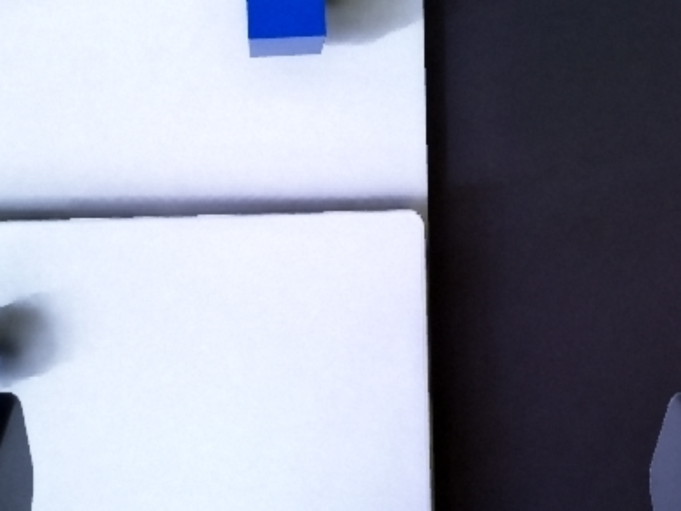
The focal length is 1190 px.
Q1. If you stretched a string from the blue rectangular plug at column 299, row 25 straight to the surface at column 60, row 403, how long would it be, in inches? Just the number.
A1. 2.8

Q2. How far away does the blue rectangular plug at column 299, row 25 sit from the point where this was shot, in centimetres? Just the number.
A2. 18.3

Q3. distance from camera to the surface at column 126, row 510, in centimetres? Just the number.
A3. 19.3

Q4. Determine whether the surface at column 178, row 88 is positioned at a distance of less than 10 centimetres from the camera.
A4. nope

